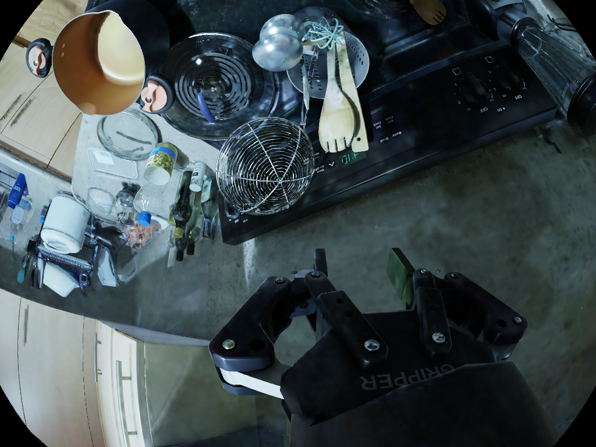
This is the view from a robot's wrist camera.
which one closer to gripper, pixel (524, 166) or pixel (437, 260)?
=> pixel (437, 260)
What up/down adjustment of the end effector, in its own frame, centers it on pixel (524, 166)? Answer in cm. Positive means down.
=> -9.0
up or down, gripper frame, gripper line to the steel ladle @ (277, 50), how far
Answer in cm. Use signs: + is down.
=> -19.9
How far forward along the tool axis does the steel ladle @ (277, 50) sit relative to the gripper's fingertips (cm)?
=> 11.3
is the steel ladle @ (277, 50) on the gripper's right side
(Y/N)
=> N
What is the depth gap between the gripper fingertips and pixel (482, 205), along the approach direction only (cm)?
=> 17.3
